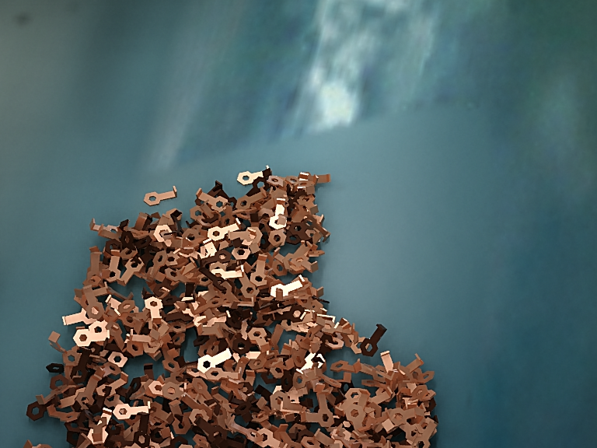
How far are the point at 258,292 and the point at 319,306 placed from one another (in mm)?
19

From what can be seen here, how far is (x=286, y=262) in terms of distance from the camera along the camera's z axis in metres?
0.571

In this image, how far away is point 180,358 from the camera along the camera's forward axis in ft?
1.787

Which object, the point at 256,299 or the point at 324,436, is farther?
the point at 256,299

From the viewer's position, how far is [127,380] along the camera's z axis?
54.1 centimetres

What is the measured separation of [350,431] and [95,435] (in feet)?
0.238

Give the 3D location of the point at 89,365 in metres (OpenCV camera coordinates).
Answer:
(-0.061, 0.041, 0.545)

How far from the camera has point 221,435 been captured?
52.9 centimetres

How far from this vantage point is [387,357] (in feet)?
1.799

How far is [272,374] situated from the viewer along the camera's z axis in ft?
1.786

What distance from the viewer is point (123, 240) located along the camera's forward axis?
573 millimetres

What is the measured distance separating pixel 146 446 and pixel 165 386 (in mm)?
20

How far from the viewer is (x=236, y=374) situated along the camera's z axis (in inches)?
21.32

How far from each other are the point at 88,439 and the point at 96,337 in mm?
40

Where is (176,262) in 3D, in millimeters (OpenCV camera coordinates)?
(-37, 12, 571)

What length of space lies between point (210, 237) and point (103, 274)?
0.035 meters

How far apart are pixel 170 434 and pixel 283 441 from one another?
1.26 inches

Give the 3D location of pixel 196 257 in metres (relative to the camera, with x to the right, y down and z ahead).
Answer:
(-0.031, 0.010, 0.573)

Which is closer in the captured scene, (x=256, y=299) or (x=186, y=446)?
(x=186, y=446)

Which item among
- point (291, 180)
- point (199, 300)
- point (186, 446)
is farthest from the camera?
point (291, 180)

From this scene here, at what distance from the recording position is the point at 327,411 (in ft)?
1.746

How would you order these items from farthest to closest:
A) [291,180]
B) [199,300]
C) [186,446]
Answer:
[291,180]
[199,300]
[186,446]
